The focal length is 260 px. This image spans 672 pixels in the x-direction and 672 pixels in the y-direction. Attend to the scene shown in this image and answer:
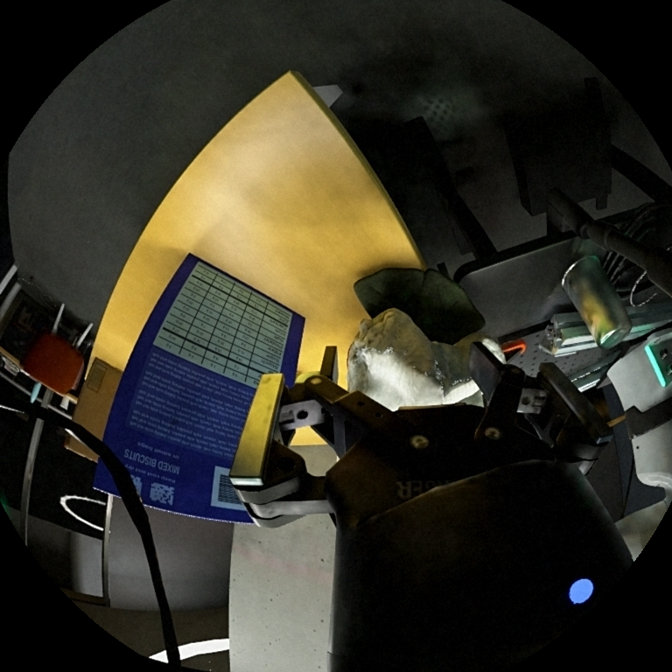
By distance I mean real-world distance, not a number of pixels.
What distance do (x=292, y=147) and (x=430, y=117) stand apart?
796 mm

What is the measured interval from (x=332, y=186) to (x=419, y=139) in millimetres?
742

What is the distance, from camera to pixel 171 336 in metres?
0.19

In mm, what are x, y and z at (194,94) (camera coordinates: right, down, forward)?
(-475, -813, 496)

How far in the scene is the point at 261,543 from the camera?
0.90m

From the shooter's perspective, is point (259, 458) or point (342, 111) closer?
point (259, 458)

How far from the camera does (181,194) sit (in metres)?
0.17

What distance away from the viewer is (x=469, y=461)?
0.221 feet

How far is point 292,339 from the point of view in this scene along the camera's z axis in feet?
0.94

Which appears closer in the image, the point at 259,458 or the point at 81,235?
the point at 259,458

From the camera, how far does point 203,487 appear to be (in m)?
0.16

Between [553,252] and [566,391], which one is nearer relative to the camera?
[566,391]

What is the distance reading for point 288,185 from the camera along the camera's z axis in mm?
174

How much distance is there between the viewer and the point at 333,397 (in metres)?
0.10

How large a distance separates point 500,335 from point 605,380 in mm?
326

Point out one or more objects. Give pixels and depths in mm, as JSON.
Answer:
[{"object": "cup", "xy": [595, 302], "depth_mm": 167}]

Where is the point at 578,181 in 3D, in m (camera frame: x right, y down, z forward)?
(0.886, -0.563, 0.514)

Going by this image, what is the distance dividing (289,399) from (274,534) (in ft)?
3.94
